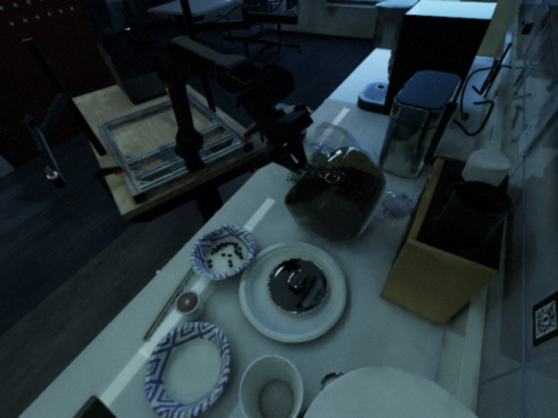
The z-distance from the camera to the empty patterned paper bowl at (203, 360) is 49.8 cm.
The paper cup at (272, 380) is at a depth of 46.3 cm.
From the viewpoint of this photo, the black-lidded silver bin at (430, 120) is 65.2 cm away.
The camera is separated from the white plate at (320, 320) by 52.3 cm.
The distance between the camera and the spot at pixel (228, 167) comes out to 106.9 cm.
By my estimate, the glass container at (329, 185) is 53.2 cm from the camera.
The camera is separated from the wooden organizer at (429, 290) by 45.7 cm.
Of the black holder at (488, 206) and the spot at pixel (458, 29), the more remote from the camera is the spot at pixel (458, 29).
